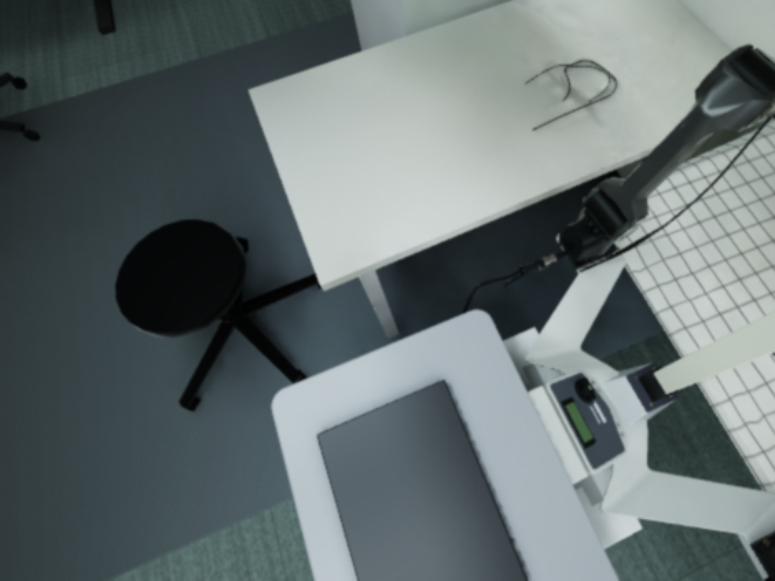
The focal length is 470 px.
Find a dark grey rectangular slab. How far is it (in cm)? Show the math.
Position in the image: (445, 525)
Endpoints: (344, 538), (486, 479)
Size in the image = sqrt((486 - 344)^2 + (538 - 479)^2) = 154 px
Physical size ≈ 23.1 cm
Depth = focal length * physical size / size in the image = 470 * 23.1 / 154 = 70.5 cm
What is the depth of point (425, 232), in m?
1.023
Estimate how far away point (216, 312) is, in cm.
125.0
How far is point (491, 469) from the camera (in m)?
0.762
